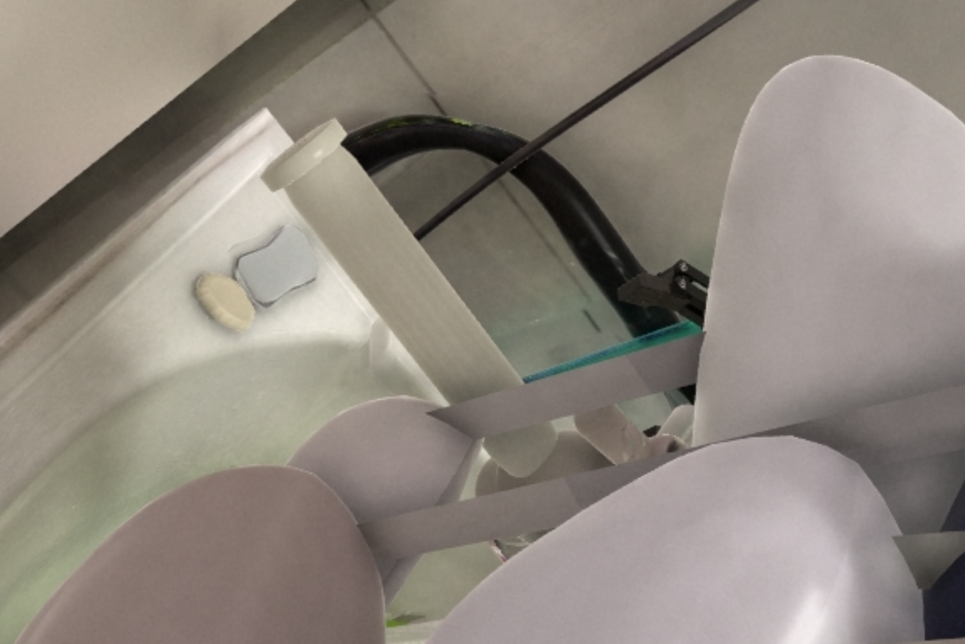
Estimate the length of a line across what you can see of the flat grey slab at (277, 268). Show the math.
Actual span ≈ 3.2 cm
Opposite edges: (263, 247), (292, 290)
Span in pixels = √((292 - 263)² + (290 - 247)²) = 52 px
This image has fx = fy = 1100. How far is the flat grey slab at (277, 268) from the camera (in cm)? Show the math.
Depth = focal length × actual span / span in pixels = 1100 × 3.2 / 52 = 67.7 cm
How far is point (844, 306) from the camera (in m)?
0.230
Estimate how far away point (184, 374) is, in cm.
62.0
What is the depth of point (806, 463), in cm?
19.6
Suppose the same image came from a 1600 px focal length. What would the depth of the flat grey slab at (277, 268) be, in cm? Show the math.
Depth = focal length × actual span / span in pixels = 1600 × 3.2 / 52 = 98.5 cm
